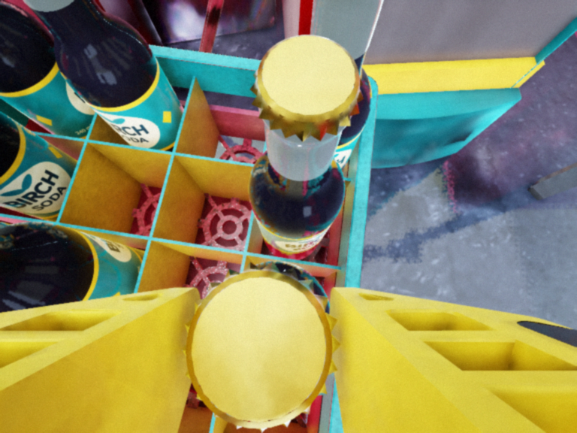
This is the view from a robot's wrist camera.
What's the z-distance of the dark glass bottle at column 288, row 330 from the camera?
About 5 cm from the camera.
Work out how far the spot at pixel column 222, row 62 is from the camera's viewpoint.
21 cm.
Tell me the distance between the camera and the spot at pixel column 539, row 310.
It's roughly 73 cm from the lens.
Is the spot at pixel column 382, row 143 nearer the camera than the spot at pixel column 451, row 13, or is it the reverse?
the spot at pixel column 451, row 13
